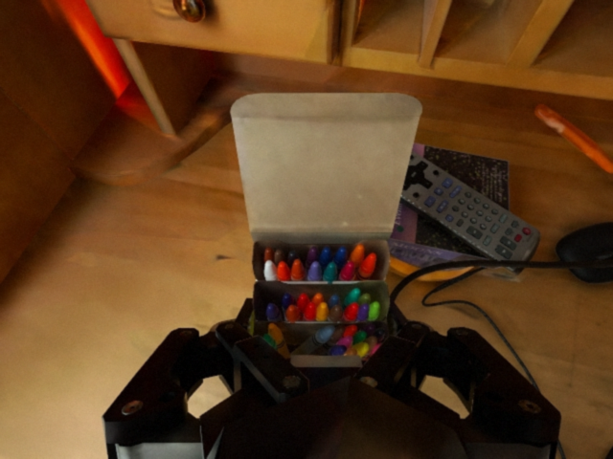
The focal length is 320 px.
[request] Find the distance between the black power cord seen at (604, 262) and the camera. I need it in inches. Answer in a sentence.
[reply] The camera is separated from the black power cord seen at (604, 262) by 9.2 inches.
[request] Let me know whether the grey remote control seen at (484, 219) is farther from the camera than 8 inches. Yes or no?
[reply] Yes
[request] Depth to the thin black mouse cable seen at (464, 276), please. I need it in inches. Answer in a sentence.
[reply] The estimated depth of the thin black mouse cable seen at (464, 276) from the camera is 12.5 inches.
